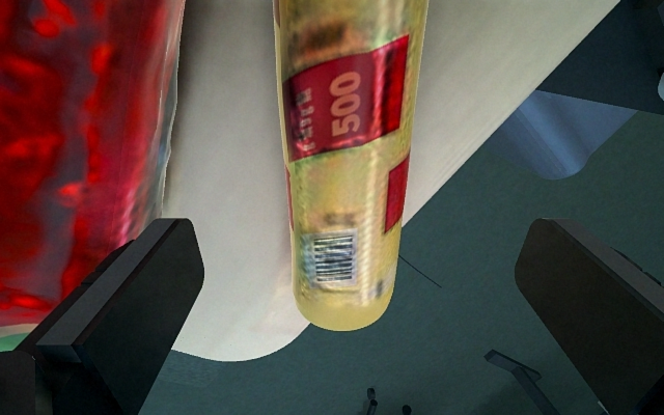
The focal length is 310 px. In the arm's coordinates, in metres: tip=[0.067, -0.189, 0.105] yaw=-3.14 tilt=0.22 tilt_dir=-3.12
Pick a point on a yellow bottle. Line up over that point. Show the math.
Yellow bottle: pixel (358, 83)
Where the gripper would land: (327, 175)
Error right in the image ≈ 0.010 m
Error up in the image ≈ 0.034 m
Image right, in the arm's axes = (cos(yaw), sin(yaw)) = (cos(-3.14), sin(-3.14)) = (-1.000, -0.002)
Image up, in the arm's axes = (-sin(yaw), cos(yaw)) = (0.002, -1.000)
Move = error right * image right + error up * image up = 0.010 * (-1.000, -0.002) + 0.034 * (0.002, -1.000) = (-0.010, -0.034) m
Target = tip + move = (0.067, -0.189) + (-0.010, -0.034) = (0.057, -0.223) m
Distance to move = sqrt((-0.010)^2 + (-0.034)^2) = 0.035 m
Lined up before moving (within 0.02 m)? 0.035 >= 0.02, so no
